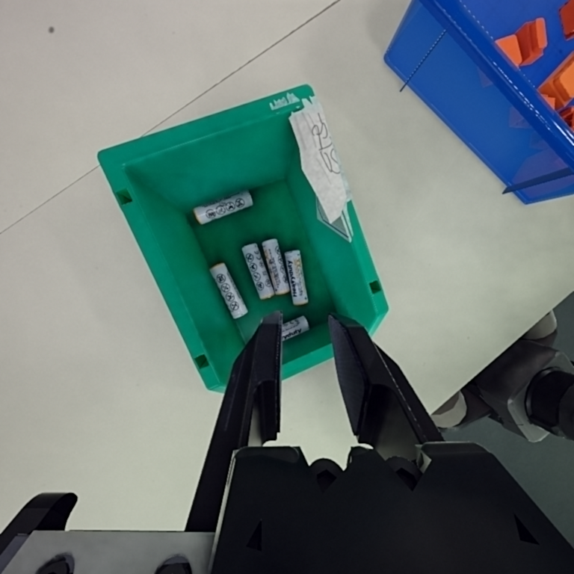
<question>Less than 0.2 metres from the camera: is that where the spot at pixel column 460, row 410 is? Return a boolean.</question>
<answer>false</answer>
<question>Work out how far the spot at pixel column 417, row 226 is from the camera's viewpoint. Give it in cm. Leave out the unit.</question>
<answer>21.0</answer>
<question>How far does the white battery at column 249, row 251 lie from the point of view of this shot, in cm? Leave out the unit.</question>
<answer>17.3</answer>
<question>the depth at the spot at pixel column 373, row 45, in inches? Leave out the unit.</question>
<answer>7.6</answer>
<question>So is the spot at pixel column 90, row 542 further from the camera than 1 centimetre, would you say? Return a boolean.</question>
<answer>true</answer>
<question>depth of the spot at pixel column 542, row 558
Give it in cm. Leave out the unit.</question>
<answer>1.8</answer>
